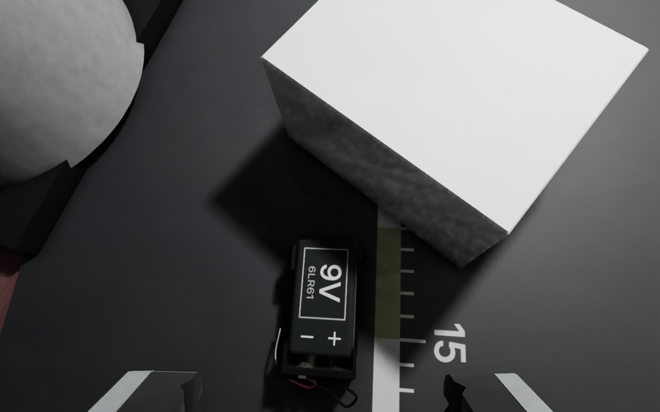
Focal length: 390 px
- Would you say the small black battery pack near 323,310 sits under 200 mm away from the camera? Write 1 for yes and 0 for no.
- 1
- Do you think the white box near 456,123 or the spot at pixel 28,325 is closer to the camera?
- The white box near 456,123.
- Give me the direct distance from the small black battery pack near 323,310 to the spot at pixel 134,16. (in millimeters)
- 194 mm.
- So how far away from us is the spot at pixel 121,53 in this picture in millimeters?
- 201 mm.
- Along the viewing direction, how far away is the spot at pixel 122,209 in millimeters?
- 199 mm.
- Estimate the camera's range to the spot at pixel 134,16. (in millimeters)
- 218 mm.
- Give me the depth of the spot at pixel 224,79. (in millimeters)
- 218 mm.
